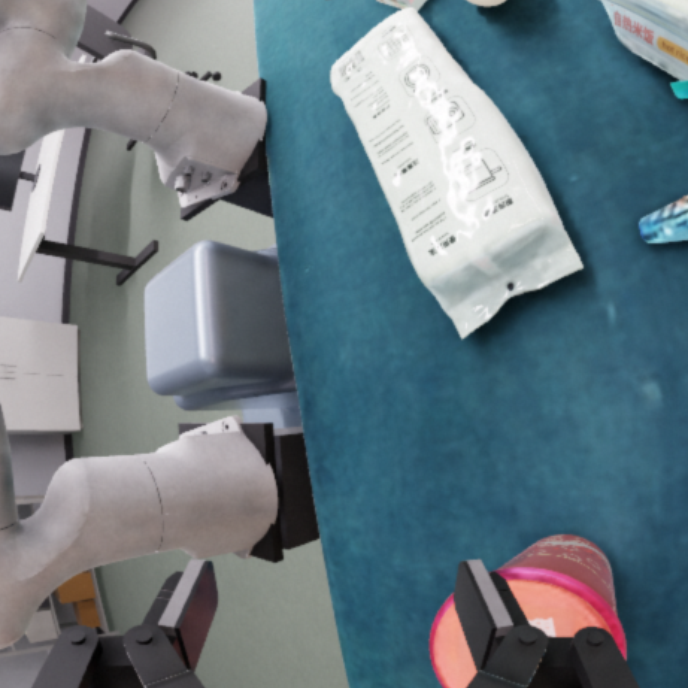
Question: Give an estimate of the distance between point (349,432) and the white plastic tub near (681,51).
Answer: 451 millimetres.

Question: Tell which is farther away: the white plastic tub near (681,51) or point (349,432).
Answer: Point (349,432).

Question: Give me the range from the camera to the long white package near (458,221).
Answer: 292 millimetres.

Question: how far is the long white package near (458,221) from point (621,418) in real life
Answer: 188 millimetres.

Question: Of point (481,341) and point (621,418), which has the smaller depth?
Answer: Point (621,418).

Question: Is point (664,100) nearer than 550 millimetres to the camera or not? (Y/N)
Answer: Y.

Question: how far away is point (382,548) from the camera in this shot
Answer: 386 millimetres.

